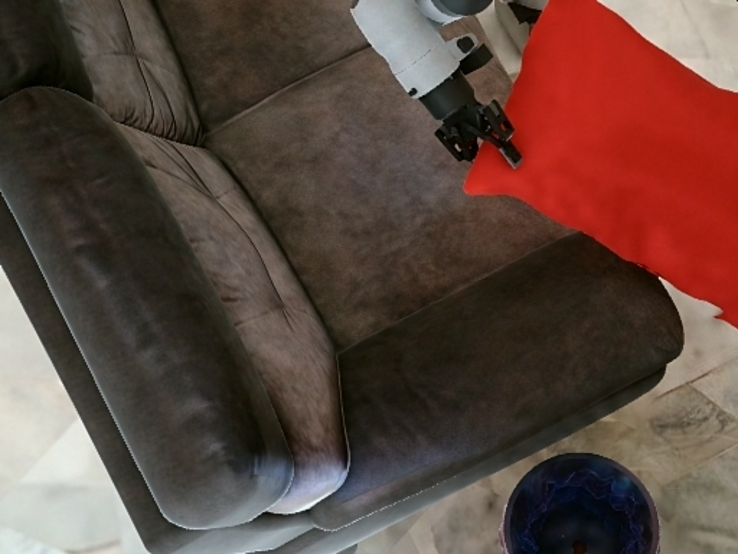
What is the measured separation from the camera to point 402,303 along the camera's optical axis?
2.99 meters

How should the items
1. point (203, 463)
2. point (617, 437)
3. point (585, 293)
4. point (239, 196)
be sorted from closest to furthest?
point (203, 463)
point (585, 293)
point (239, 196)
point (617, 437)

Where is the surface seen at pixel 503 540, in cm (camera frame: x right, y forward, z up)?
(23.1, 306.7, -45.1)

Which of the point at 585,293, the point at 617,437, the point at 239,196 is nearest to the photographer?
the point at 585,293

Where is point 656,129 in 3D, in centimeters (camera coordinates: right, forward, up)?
(43.6, 271.0, 22.4)

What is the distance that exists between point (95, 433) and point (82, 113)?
0.48m

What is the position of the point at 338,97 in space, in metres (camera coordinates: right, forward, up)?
(-0.053, 3.084, 0.310)

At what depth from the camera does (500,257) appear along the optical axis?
299.2 cm

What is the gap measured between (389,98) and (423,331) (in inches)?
17.13

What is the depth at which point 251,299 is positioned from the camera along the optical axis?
9.165ft

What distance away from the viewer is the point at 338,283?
118.29 inches

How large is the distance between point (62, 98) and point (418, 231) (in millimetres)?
670

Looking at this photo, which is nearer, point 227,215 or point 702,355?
point 227,215

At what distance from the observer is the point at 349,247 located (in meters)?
3.01

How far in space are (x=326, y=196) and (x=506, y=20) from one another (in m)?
0.73

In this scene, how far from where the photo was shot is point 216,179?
3012 mm

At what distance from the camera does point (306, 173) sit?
3.05m

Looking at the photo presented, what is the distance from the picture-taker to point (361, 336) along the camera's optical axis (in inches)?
117.86

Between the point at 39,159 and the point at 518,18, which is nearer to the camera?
the point at 39,159

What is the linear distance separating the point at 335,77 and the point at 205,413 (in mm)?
847

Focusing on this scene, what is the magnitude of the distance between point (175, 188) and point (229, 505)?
1.964 feet

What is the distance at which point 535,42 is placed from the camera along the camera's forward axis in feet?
8.93

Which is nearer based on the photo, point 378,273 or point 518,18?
point 378,273
